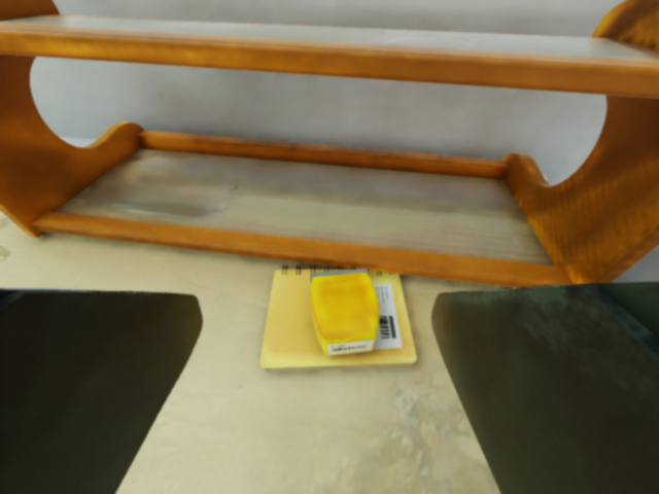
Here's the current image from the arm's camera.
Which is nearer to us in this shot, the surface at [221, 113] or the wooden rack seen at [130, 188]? wooden rack seen at [130, 188]
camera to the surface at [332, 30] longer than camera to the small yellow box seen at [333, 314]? yep
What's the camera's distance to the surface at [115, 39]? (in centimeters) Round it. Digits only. 14
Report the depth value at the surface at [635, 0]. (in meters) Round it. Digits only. 0.19
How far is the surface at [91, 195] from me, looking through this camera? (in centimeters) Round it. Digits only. 29
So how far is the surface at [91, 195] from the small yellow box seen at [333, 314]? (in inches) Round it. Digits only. 12
